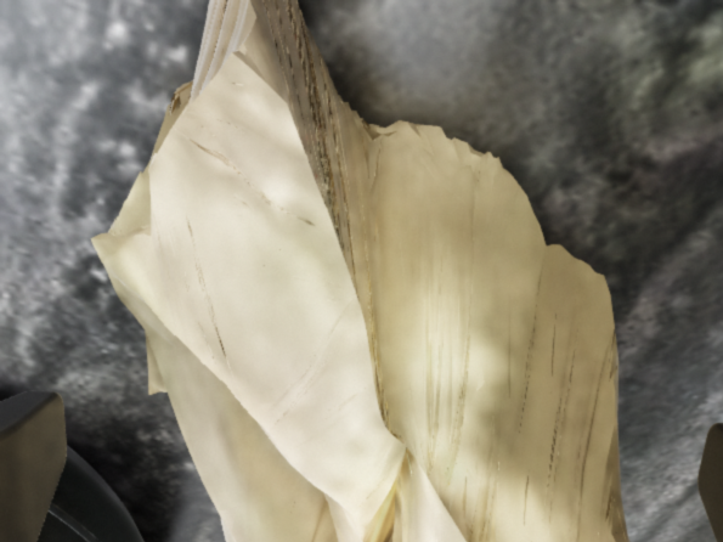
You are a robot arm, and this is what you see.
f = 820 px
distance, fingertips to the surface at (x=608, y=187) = 4.9 centimetres
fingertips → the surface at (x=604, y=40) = 6.0 centimetres
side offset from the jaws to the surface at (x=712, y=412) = 6.3 centimetres to the right
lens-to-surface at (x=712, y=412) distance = 15.6 centimetres
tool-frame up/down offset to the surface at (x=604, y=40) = 5.2 centimetres up
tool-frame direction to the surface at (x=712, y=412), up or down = down
